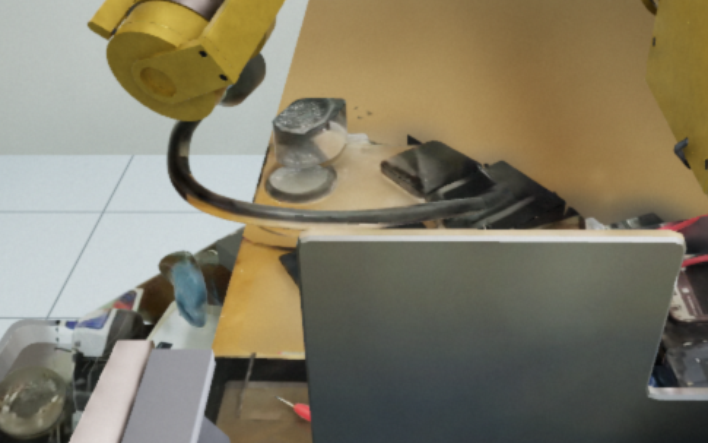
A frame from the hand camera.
In terms of distance to the camera, which is greater: the grey faceted block at (324, 123) or the surface at (289, 394)?

The grey faceted block at (324, 123).

What is the distance between the camera and the surface at (151, 385)?

9.6 centimetres.

Need the farther of the surface at (205, 383) and the surface at (282, 350) from the camera.

The surface at (282, 350).

the surface at (590, 369) further than 20 centimetres from cam

No.

Which of the surface at (524, 247) and the surface at (282, 303) is at the front, depth-wise?

The surface at (524, 247).

